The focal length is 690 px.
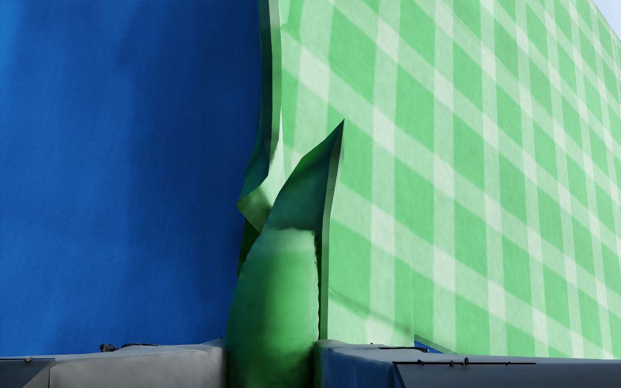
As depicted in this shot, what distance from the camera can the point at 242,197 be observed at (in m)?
0.135

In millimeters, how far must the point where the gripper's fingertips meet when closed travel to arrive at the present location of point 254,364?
18

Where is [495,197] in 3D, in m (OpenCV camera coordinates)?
(0.082, 0.001, 0.308)

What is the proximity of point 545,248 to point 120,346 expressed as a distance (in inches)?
9.47

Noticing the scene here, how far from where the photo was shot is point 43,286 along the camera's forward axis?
14.5 centimetres

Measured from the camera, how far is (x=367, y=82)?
0.251 meters

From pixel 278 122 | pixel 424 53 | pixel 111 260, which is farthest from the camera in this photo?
pixel 424 53

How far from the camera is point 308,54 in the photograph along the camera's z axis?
224mm

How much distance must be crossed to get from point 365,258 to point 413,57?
0.337ft

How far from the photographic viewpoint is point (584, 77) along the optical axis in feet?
1.495

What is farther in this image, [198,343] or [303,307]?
[198,343]

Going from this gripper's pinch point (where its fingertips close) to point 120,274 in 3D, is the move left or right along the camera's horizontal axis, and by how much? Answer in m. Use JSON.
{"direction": "left", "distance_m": 0.038}

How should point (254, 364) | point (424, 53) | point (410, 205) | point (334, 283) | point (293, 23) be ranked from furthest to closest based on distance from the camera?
1. point (424, 53)
2. point (410, 205)
3. point (293, 23)
4. point (334, 283)
5. point (254, 364)

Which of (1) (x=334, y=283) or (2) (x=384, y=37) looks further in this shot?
(2) (x=384, y=37)

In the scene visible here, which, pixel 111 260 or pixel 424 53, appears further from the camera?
pixel 424 53

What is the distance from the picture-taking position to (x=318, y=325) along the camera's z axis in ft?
0.394

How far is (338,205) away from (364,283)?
0.083 feet

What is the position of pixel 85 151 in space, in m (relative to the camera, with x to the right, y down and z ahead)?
(-0.052, -0.010, 0.161)

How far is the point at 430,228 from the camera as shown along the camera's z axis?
259 mm

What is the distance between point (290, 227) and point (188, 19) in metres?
0.097

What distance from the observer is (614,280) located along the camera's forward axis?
400 millimetres

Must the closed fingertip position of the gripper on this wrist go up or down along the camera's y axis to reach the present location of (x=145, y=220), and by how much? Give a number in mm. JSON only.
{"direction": "up", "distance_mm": 22}

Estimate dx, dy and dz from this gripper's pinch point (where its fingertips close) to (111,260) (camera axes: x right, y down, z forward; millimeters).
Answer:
(-40, -13, 38)

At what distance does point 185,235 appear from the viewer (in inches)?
6.96

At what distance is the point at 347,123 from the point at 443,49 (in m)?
0.096

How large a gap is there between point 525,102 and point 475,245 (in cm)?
11.6

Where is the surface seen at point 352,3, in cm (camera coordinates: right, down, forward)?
(1.5, -7.1, 25.6)
